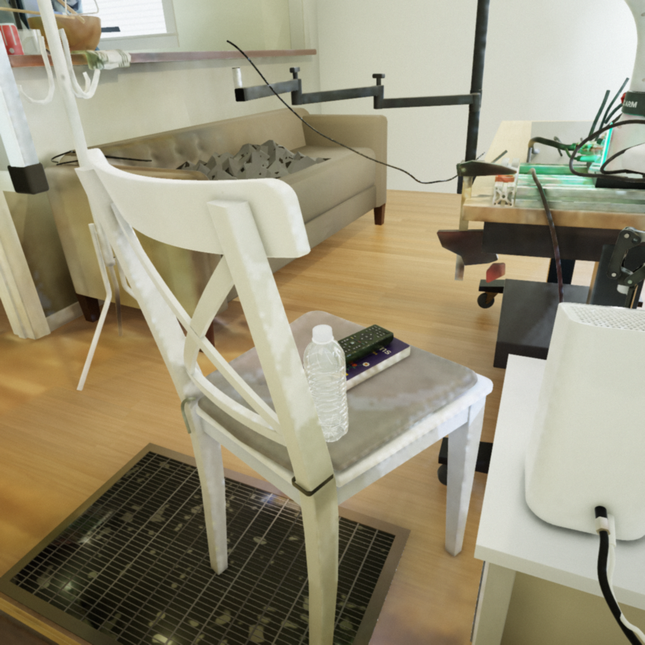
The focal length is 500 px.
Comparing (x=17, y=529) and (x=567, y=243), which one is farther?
(x=17, y=529)

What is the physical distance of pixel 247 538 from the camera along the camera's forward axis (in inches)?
48.63

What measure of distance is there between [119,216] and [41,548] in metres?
0.958

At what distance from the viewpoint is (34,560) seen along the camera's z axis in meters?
1.204

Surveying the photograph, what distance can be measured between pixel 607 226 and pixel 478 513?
0.759 m

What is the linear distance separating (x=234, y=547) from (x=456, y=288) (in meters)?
1.688

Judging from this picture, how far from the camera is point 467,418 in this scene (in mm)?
956

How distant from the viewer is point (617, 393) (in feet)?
1.263

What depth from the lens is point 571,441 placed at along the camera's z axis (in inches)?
16.39

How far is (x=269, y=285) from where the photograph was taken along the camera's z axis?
0.544 meters

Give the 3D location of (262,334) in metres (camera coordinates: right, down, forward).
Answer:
(-0.068, 0.014, 0.568)

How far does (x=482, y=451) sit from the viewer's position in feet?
4.261

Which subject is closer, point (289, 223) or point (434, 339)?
point (289, 223)

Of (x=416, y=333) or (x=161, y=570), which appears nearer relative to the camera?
(x=161, y=570)

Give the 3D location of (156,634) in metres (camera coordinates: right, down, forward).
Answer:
(-0.342, 0.642, 1.038)

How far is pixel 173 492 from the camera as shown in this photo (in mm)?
1378

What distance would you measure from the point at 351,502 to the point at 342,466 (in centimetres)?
60.6
